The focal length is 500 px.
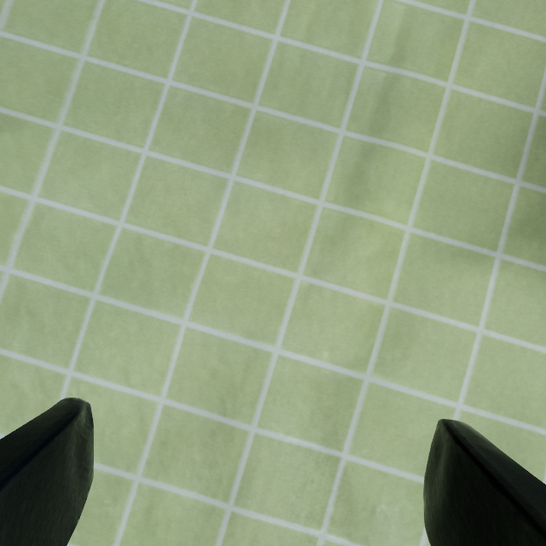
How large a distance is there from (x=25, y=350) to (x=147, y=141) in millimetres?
122

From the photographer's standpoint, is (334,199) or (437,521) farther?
(334,199)

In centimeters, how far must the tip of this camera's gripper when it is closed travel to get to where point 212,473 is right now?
14.7

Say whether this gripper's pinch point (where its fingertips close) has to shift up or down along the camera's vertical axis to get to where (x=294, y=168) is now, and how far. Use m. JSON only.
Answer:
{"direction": "up", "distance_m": 0.092}

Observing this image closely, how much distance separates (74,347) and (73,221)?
6.4cm

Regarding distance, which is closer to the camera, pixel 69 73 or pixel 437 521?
pixel 437 521

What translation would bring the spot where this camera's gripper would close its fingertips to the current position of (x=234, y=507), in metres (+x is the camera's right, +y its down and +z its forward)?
(-0.018, 0.075, 0.129)

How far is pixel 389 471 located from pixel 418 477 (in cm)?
1.5

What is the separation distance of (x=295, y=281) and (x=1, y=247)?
5.93 inches

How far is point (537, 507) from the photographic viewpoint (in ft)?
0.257

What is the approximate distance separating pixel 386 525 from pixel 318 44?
0.809 feet

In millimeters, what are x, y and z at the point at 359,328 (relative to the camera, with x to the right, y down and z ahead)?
(43, 28, 252)

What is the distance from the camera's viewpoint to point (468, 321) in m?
0.251

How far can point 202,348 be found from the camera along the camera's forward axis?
247 millimetres

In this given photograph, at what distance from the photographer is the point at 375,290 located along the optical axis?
0.832 ft

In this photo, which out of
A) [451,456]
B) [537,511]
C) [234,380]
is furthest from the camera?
[234,380]

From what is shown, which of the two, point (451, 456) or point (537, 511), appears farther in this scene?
point (451, 456)

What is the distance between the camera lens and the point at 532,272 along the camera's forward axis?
25.5 cm

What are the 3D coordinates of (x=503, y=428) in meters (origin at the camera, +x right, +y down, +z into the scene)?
(0.113, 0.077, 0.247)

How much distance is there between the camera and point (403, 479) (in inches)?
9.71

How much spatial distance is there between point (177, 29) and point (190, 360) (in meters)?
0.173

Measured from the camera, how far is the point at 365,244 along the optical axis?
255 millimetres

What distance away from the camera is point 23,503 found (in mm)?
84

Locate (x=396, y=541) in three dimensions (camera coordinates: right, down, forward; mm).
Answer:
(60, 130, 243)

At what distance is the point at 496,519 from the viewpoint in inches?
3.30

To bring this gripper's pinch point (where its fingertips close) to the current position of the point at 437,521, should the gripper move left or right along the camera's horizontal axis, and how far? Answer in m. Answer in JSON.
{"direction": "right", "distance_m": 0.035}

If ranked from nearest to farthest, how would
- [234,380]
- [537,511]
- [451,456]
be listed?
[537,511] < [451,456] < [234,380]
